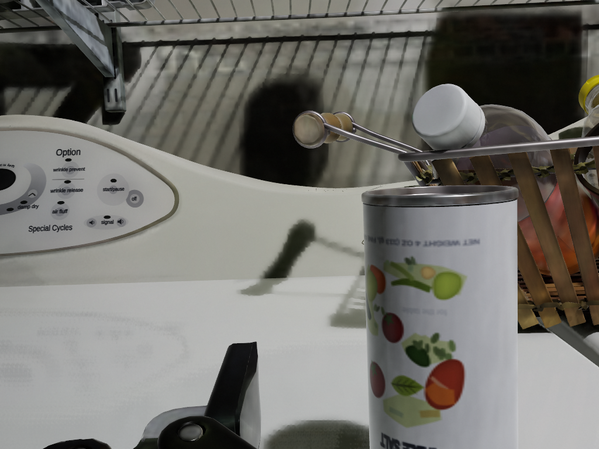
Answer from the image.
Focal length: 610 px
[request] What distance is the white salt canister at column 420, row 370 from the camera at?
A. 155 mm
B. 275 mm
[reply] A
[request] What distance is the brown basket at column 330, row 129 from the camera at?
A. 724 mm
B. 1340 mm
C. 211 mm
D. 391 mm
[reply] D
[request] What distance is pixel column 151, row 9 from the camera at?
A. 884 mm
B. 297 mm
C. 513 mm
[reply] A
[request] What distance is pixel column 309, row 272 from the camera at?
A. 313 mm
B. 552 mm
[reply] B
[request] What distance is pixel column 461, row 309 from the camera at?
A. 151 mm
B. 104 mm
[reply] A
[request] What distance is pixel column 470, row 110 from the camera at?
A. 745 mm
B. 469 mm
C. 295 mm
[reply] C
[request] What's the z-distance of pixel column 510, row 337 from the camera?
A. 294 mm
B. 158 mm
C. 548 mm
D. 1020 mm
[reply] B
